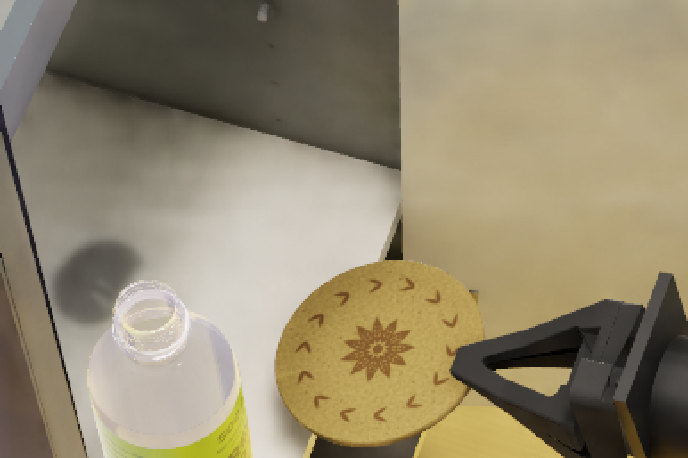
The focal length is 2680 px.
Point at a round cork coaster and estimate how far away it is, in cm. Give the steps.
Position in the image: (341, 337)
Opposite edges: (283, 402), (477, 305)
Apparent span = √((477 - 283)² + (402 - 305)²) = 217 px
True span ≈ 9.8 cm
Distance from the camera = focal length · true span / apparent span = 2680 · 9.8 / 217 = 121.0 cm
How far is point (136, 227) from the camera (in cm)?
128.6
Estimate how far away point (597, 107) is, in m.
1.20
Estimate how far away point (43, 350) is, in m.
0.72
